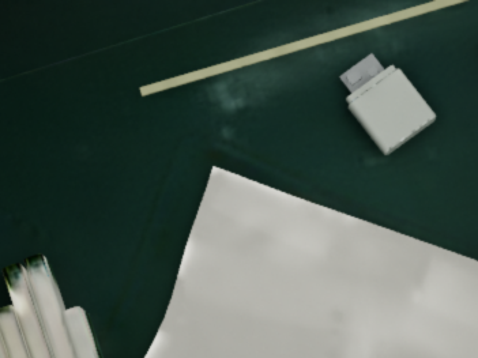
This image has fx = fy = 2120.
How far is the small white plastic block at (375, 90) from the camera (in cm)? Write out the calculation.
Physical size ≈ 6.1 cm
Opposite edges: (355, 64), (411, 137)
Apparent size = sqrt((411 - 355)^2 + (137 - 64)^2) = 92 px
Distance = focal length * physical size / apparent size = 2120 * 6.1 / 92 = 140.6 cm
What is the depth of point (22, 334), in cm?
130.2
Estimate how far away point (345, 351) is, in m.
1.32
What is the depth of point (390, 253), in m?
1.33
